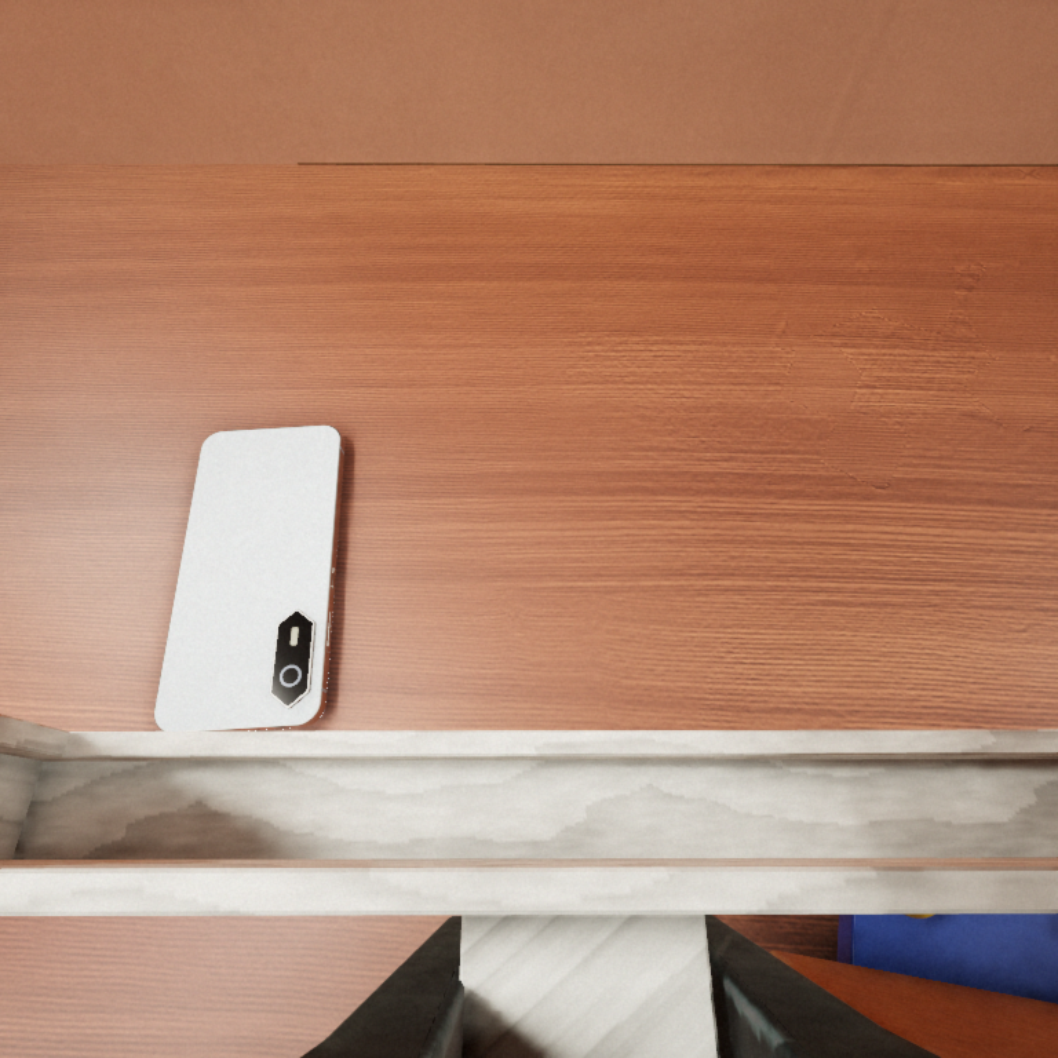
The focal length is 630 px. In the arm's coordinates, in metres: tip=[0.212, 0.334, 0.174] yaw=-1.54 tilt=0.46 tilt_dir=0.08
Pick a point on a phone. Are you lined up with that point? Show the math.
Phone: pixel (285, 492)
Spot straight below the gripper: (553, 862)
Gap right in the image ≈ -0.126 m
Gap up in the image ≈ 0.159 m
Image right, in the arm's axes = (cos(yaw), sin(yaw)) = (cos(-1.54), sin(-1.54)) = (0.031, -1.000)
Image up, in the arm's axes = (-sin(yaw), cos(yaw)) = (1.000, 0.031)
Move = gap right * image right + gap up * image up = -0.126 * (0.031, -1.000) + 0.159 * (1.000, 0.031) = (0.155, 0.131) m
Goal = tip + move = (0.212, 0.334) + (0.155, 0.131) = (0.367, 0.465) m
Distance to move = sqrt(0.155^2 + 0.131^2) = 0.203 m
Lined up (within 0.02 m)? 0.203 >= 0.02, so no
